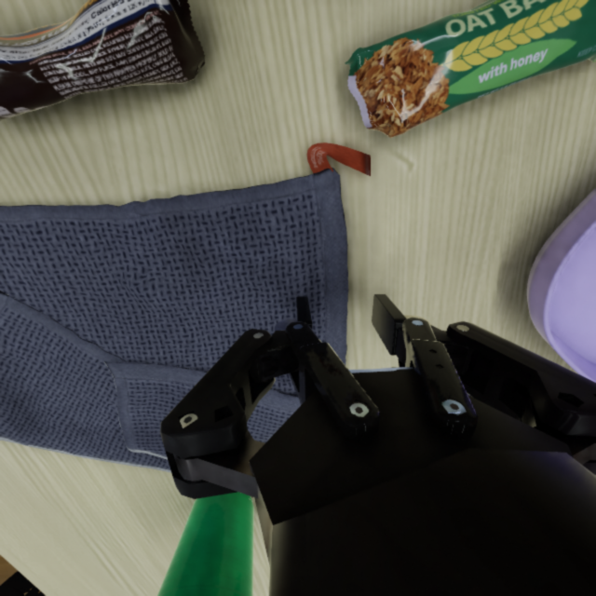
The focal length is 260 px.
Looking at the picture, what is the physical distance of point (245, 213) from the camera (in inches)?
6.18

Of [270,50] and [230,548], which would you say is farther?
[230,548]

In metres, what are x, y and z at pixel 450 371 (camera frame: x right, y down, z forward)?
(0.049, 0.023, 0.084)

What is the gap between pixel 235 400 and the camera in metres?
0.080

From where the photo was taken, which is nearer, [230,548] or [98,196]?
[98,196]

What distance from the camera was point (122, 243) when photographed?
6.31 inches

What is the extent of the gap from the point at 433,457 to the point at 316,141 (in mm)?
153

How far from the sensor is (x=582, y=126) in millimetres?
150

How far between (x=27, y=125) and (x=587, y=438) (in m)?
0.269

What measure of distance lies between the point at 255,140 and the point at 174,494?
1.037ft

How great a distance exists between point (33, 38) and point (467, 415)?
219 millimetres

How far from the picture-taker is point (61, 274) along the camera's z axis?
166 mm

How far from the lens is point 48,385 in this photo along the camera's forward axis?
198 millimetres

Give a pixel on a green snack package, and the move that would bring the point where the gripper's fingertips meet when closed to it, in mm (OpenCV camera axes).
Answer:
(452, 75), offset (41, -105, -54)

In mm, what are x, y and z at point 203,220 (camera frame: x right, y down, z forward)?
(-56, -46, 157)

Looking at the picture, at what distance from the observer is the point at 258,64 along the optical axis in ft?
0.437

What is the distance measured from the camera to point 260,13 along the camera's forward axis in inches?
4.96

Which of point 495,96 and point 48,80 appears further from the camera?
point 495,96
